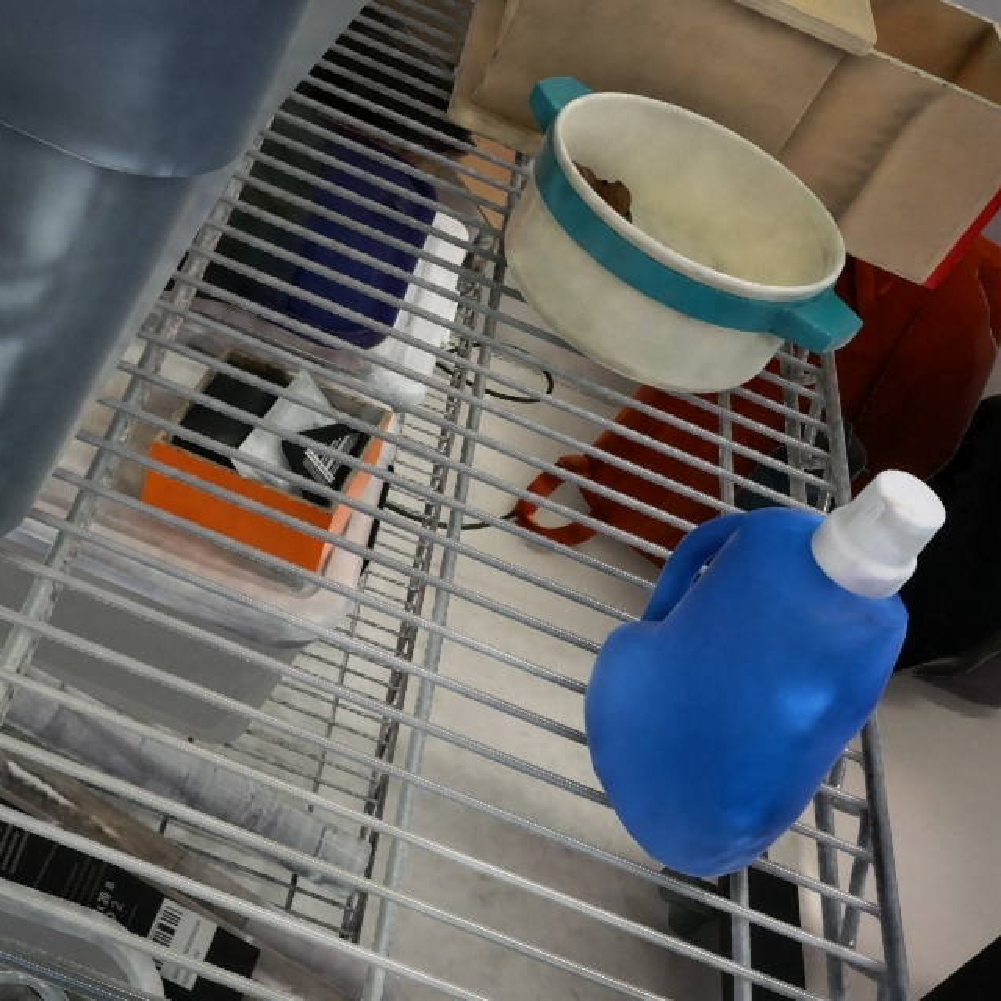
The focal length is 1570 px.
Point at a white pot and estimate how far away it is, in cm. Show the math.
Position in the image: (698, 288)
Opposite edges: (514, 206), (831, 289)
Size in the image = sqrt((831 - 514)^2 + (289 - 206)^2) = 328 px
Physical size: about 12.4 cm
Distance = focal length * physical size / size in the image = 1570 * 12.4 / 328 = 59.4 cm
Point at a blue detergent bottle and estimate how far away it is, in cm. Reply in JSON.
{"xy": [699, 717], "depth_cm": 41.3}
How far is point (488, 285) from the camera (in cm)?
62.9
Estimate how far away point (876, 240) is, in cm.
72.8
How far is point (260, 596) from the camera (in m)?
1.038
